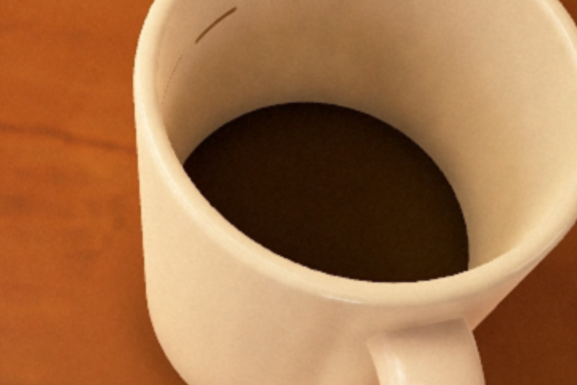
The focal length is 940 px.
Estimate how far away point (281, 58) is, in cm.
21.5
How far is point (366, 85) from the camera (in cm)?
22.5
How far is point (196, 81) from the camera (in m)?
0.199
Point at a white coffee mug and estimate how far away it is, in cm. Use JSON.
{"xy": [319, 170], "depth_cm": 22.6}
